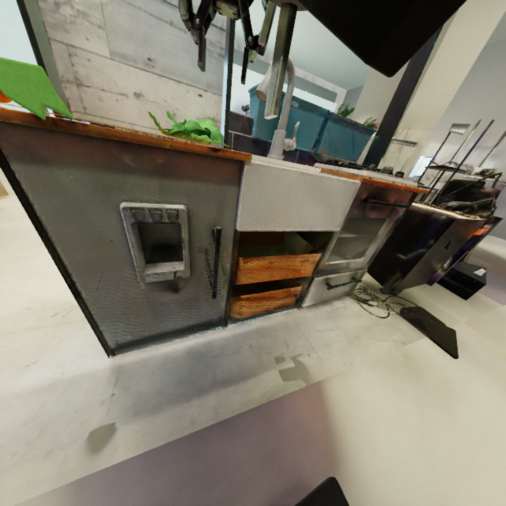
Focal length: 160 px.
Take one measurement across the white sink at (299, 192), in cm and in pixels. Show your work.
Physical size ≈ 15.1 cm
Edge pixels: (295, 230), (302, 170)
Apparent size = √((302 − 295)² + (230 − 170)²) = 60 px
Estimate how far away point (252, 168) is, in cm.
32.0
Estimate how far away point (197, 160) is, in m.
0.288
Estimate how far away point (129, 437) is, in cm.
35.2
